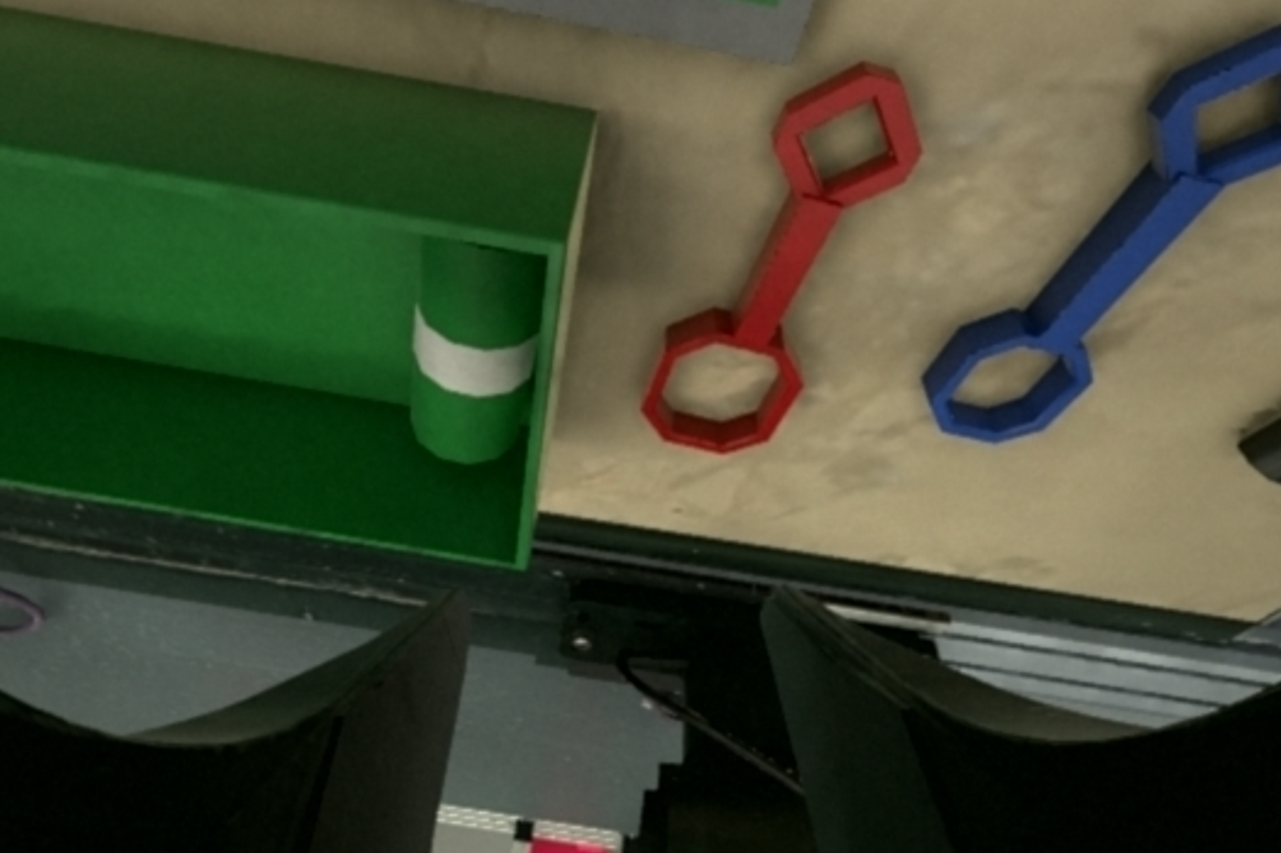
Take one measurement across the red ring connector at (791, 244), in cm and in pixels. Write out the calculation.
True span ≈ 14.3 cm
Endpoints: (688, 446), (883, 66)
Span in pixels = √((883 − 688)² + (446 − 66)²) = 427 px
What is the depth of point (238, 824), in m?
0.063
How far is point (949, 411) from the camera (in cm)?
25.1
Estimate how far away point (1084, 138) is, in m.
0.189
